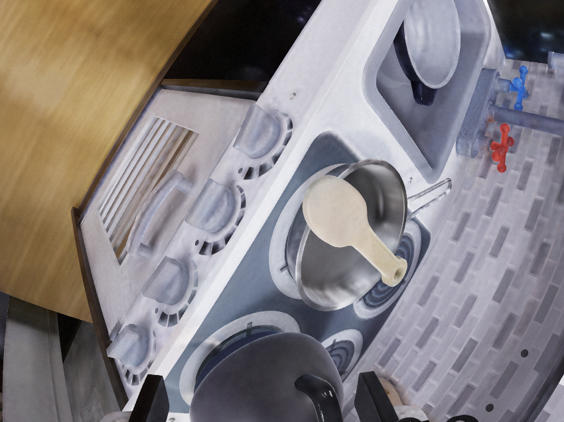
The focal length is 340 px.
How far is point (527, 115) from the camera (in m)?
0.29
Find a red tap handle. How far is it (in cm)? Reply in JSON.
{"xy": [504, 146], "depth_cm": 30.8}
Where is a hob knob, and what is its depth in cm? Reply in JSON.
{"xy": [259, 137], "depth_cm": 26.6}
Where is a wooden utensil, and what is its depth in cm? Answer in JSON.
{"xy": [330, 195], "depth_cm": 20.4}
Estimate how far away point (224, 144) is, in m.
0.33
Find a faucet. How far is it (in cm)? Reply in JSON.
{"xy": [547, 126], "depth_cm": 27.3}
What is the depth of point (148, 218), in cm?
31.6
